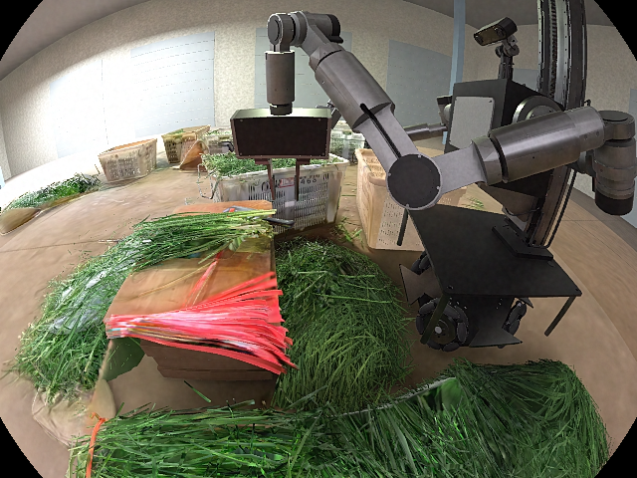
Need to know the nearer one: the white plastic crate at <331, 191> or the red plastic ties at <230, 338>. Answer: The red plastic ties.
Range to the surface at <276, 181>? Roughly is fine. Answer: About 106 cm.
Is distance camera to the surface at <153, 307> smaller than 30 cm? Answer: No.
